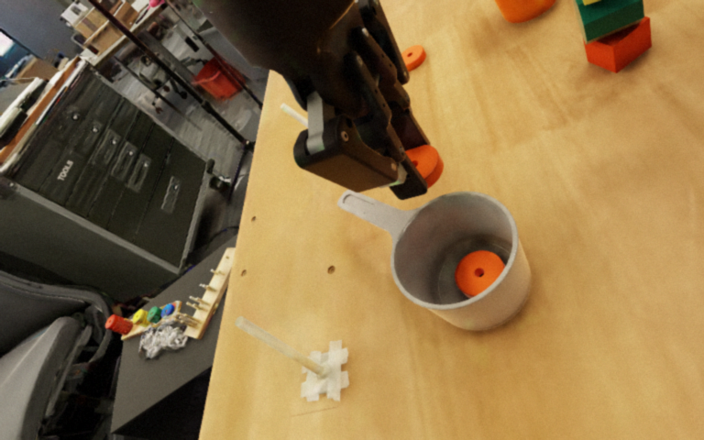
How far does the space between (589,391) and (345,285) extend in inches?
8.18

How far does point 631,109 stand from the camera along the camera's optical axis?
0.306m

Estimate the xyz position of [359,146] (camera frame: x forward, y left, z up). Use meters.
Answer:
(0.193, -0.004, 0.036)

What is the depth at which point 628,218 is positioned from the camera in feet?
0.871

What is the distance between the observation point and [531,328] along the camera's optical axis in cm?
26.4

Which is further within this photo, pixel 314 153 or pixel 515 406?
pixel 515 406

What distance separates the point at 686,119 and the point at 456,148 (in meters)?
0.171

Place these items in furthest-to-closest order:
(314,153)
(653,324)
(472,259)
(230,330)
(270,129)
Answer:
1. (270,129)
2. (230,330)
3. (472,259)
4. (653,324)
5. (314,153)

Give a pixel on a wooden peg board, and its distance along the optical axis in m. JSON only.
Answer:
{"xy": [204, 313], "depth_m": 0.879}

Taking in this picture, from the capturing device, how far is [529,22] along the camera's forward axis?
1.389 ft

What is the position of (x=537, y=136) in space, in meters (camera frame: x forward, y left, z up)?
(0.341, -0.158, 0.072)

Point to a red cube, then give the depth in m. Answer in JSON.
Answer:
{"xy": [629, 43], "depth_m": 0.314}

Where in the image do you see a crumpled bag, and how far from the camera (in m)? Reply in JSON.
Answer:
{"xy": [151, 337], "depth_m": 0.903}

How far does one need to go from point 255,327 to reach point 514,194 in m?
0.226

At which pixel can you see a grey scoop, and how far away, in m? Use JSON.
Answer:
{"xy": [412, 263], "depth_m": 0.301}

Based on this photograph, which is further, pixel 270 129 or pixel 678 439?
pixel 270 129

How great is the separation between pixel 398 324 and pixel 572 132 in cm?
21.0

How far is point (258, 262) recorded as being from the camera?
0.470 meters

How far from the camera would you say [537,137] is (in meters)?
0.340

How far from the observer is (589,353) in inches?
9.38

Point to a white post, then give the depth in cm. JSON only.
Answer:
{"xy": [327, 371], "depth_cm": 33.0}

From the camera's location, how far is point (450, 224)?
0.306 m
